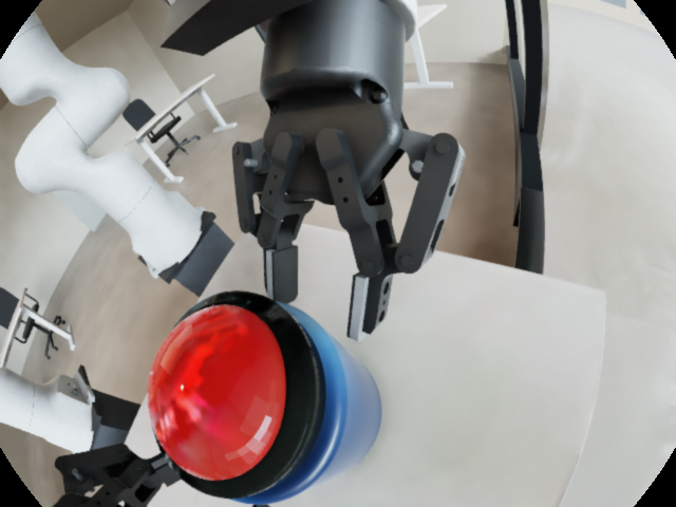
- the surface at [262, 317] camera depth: 10.6 centimeters
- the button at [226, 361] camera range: 8.3 centimeters
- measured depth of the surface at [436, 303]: 19.1 centimeters
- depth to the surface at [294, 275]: 17.3 centimeters
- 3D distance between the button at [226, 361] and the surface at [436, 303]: 15.7 centimeters
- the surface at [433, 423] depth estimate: 14.3 centimeters
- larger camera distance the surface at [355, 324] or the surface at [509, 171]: the surface at [509, 171]
